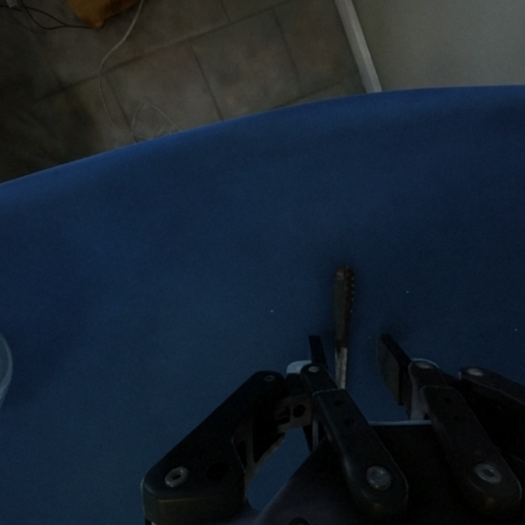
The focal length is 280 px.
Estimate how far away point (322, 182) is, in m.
0.162
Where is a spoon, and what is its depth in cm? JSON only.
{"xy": [342, 281], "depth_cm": 16.8}
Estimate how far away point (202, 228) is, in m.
0.163
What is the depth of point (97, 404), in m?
0.177
